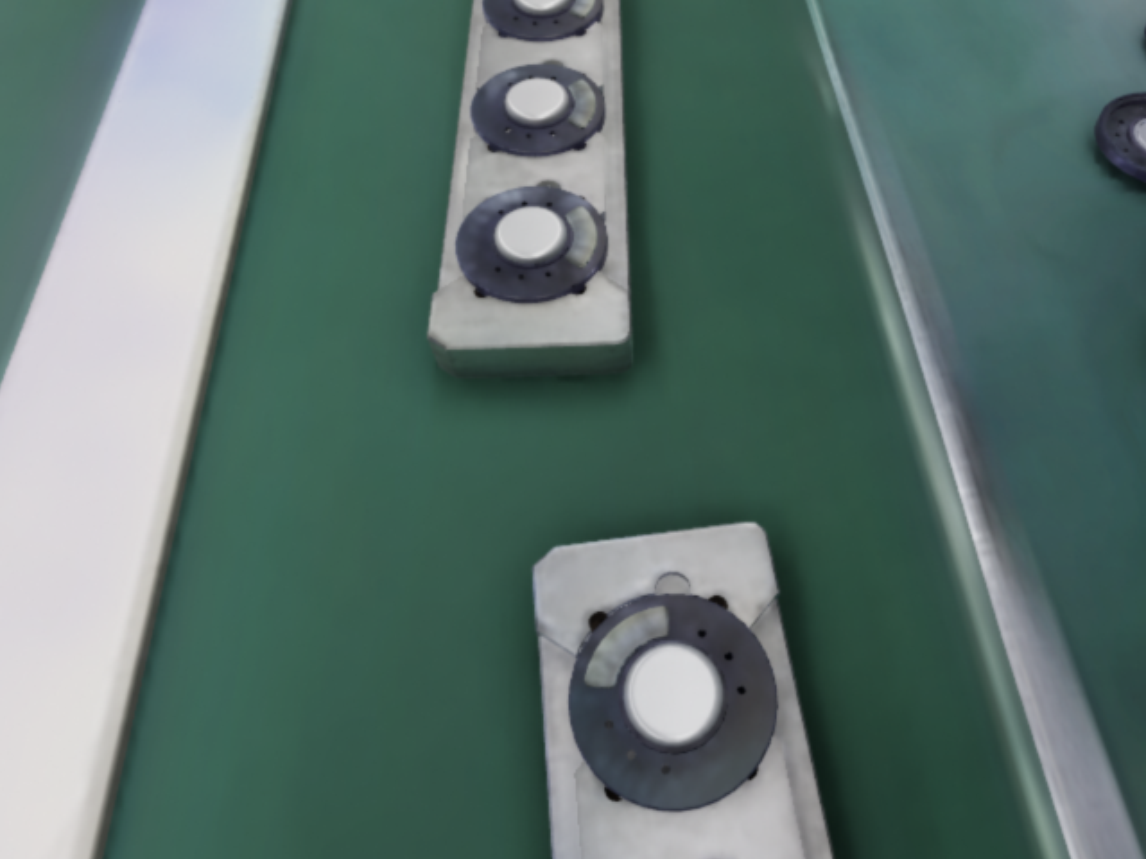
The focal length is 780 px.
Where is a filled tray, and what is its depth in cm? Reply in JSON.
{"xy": [470, 336], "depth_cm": 18.0}
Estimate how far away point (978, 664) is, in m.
0.158
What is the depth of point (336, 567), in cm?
16.5
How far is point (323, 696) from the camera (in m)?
0.152
